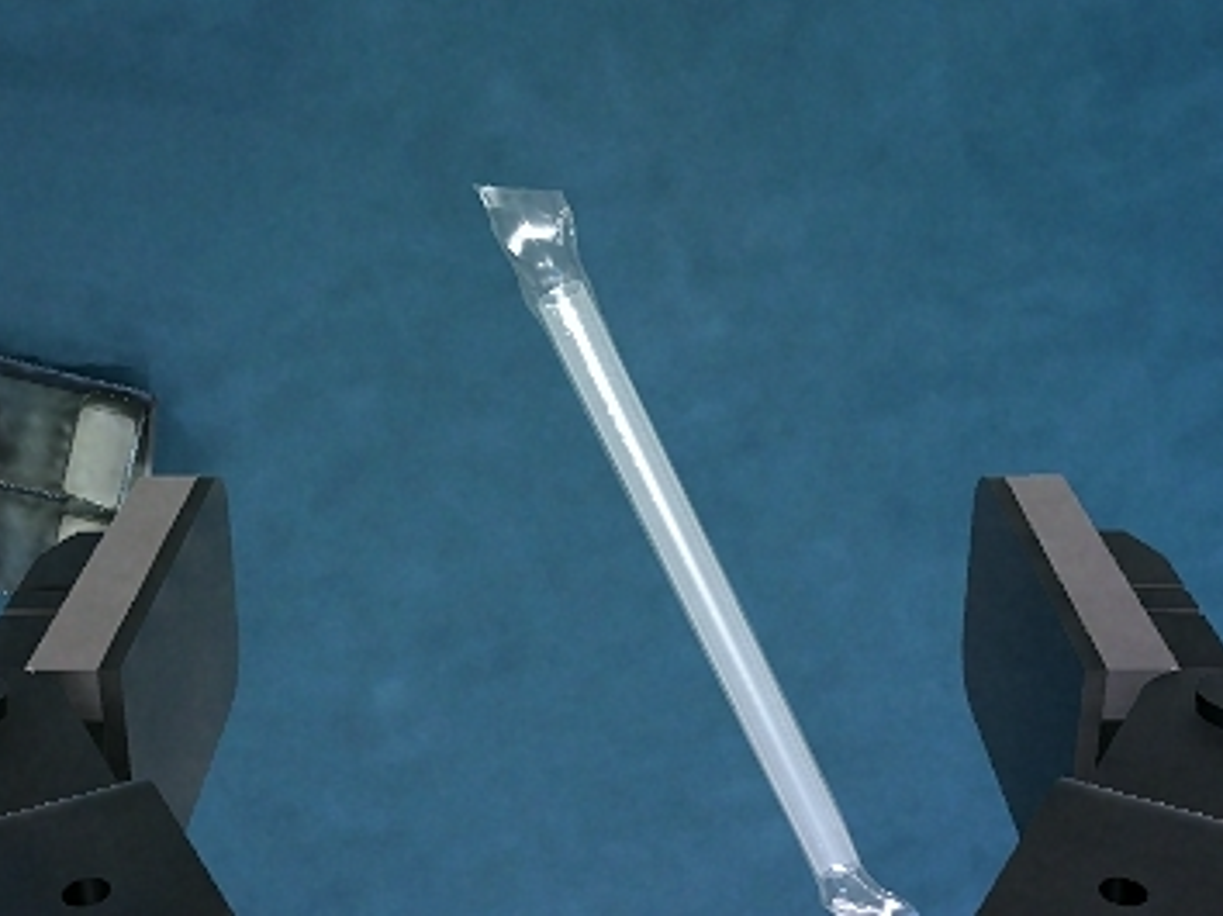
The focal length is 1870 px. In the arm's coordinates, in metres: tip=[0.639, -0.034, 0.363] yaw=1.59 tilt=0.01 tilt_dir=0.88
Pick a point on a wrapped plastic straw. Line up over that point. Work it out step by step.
Wrapped plastic straw: pixel (785, 762)
Where the gripper would land: (587, 24)
Error right in the picture ≈ 0.049 m
Error up in the picture ≈ -0.186 m
Picture right, in the arm's axes = (cos(yaw), sin(yaw)) = (cos(1.59), sin(1.59)) = (-0.019, 1.000)
Picture up, in the arm's axes = (-sin(yaw), cos(yaw)) = (-1.000, -0.019)
Move = error right × picture right + error up × picture up = 0.049 × (-0.019, 1.000) + (-0.186) × (-1.000, -0.019) = (0.185, 0.053) m
Target = tip + move = (0.639, -0.034) + (0.185, 0.053) = (0.824, 0.019) m
Length of the move = √(0.185² + 0.053²) = 0.192 m
Lined up to begin with (within 0.02 m)? 0.192 ≥ 0.02, so no
